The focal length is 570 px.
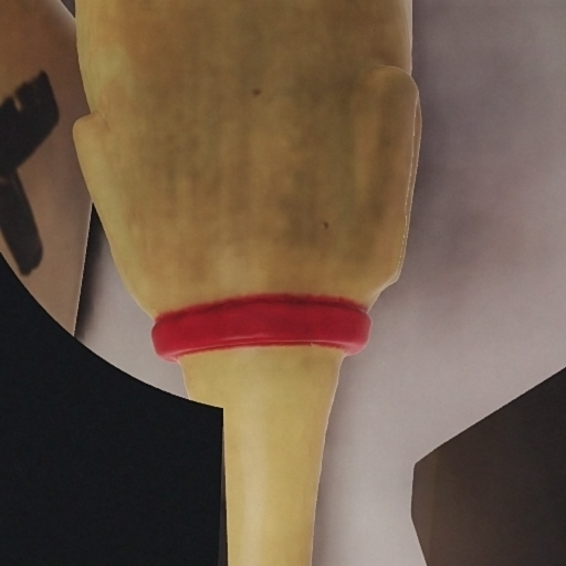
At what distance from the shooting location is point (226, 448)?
0.388ft

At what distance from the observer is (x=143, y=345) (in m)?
0.18

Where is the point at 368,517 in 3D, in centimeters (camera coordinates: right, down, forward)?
(2.3, 6.4, 15.6)

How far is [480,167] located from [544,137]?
0.76 inches

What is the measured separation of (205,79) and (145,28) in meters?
0.02

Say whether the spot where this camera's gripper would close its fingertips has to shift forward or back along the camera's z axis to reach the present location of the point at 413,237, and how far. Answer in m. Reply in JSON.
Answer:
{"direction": "forward", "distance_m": 0.056}

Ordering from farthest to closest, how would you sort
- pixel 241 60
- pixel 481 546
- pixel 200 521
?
1. pixel 241 60
2. pixel 481 546
3. pixel 200 521

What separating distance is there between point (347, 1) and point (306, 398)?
0.270ft

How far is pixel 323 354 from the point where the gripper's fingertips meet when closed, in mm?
31

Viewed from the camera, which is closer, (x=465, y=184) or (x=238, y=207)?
(x=238, y=207)

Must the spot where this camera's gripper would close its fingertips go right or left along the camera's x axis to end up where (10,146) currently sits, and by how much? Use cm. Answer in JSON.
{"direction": "left", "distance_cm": 6.0}

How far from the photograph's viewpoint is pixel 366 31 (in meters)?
0.12

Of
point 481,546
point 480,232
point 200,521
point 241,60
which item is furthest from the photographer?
point 480,232

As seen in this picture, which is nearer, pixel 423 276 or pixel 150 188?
pixel 150 188

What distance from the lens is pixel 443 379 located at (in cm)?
15.8

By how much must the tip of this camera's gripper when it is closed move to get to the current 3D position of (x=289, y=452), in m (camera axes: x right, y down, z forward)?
(0.007, -0.004, 0.008)

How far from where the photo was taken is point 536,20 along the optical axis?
17.0cm

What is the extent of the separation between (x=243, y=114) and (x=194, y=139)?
1.1 centimetres

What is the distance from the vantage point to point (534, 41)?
16.9cm

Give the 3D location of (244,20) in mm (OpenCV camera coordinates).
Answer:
(-7, -51, 111)

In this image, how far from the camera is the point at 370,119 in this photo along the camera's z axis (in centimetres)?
12.0

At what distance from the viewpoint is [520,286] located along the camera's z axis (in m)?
0.16

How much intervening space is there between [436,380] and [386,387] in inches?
0.54

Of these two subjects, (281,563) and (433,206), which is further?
(433,206)

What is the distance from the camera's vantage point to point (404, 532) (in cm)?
15.3

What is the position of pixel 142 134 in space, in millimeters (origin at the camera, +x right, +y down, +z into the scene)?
(-29, -31, 118)
